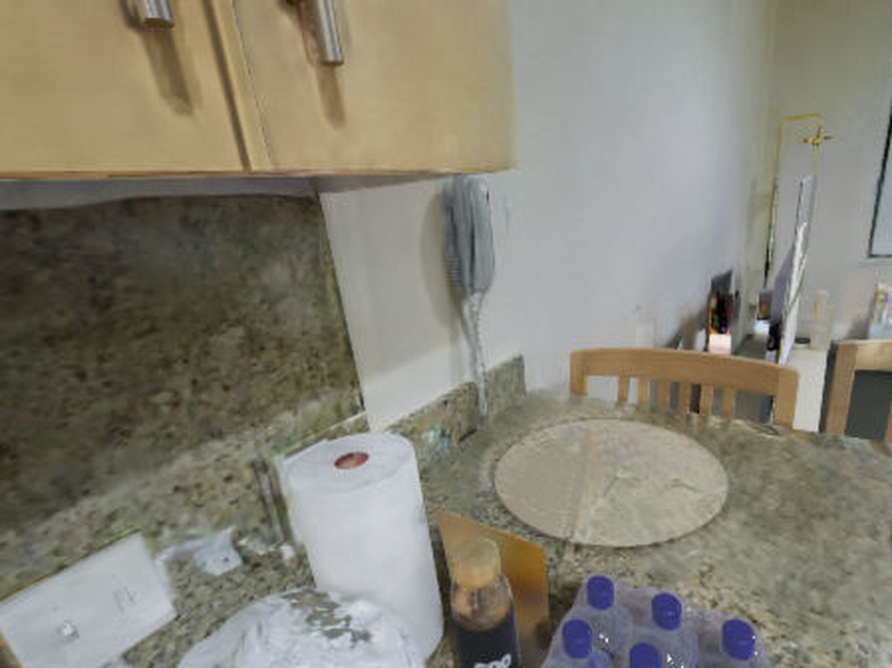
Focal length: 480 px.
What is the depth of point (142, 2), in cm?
18.9
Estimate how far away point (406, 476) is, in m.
0.557
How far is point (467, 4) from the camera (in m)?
0.382
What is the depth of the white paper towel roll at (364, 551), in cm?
55.1
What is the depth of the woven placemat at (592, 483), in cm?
74.9
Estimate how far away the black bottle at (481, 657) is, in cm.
51.1
